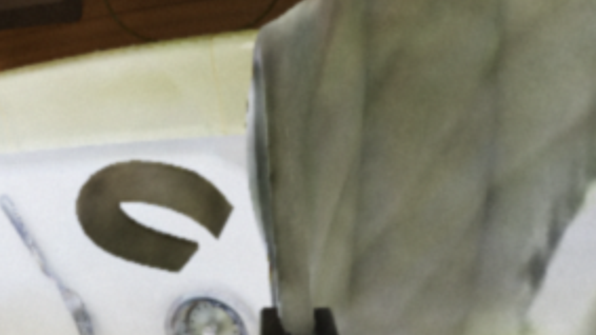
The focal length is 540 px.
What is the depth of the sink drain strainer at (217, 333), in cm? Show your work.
Real span ~ 7.6 cm
Edges: (176, 333), (242, 333)
Span in pixels = 242 - 176 = 66 px
Depth = focal length * real span / span in pixels = 540 * 7.6 / 66 = 62.2 cm
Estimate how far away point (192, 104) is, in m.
0.29
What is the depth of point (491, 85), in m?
0.23
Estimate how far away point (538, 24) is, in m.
0.21
